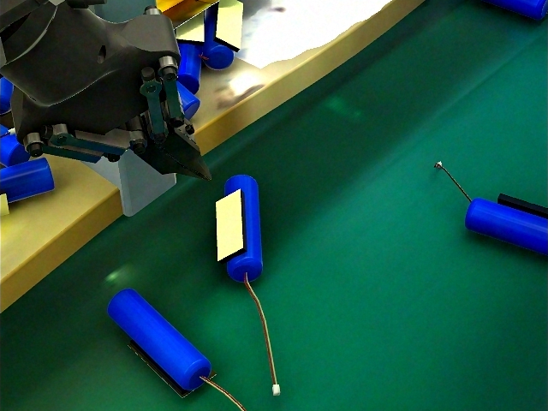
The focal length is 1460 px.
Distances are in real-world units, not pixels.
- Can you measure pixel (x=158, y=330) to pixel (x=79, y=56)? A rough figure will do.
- Around 0.17 m.
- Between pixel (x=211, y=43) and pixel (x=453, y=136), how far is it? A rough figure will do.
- The distance is about 0.16 m.
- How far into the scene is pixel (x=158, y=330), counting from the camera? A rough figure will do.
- 0.75 m, roughly.
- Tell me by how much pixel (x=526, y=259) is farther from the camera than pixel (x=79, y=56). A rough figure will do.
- By about 0.16 m.
